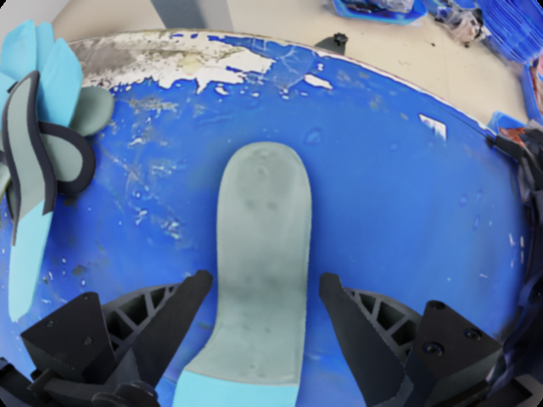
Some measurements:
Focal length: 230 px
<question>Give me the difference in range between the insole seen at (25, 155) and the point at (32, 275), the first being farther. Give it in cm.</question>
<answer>2.3</answer>
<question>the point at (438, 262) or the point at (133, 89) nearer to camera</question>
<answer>point at (438, 262)</answer>
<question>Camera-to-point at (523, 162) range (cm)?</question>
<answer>11.6</answer>
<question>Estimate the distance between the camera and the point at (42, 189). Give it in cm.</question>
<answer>11.8</answer>
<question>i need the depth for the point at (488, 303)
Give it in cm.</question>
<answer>12.2</answer>
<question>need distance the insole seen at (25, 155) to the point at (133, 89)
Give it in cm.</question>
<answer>11.5</answer>
